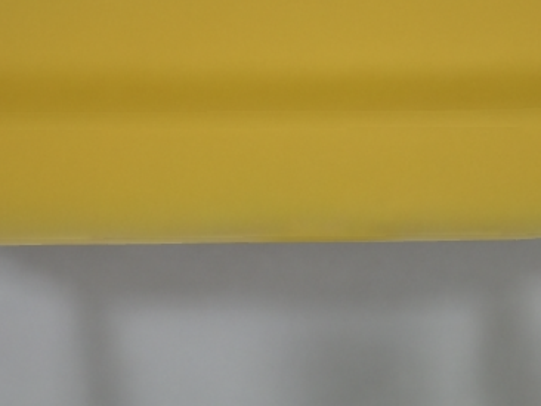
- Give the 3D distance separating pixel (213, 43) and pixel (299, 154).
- Roughly 0.015 metres in a straight line.
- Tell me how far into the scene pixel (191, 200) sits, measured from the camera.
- That's 0.073 metres.
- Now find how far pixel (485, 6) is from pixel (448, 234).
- The distance is about 0.024 metres.
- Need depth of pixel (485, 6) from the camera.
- Depth: 0.070 metres.
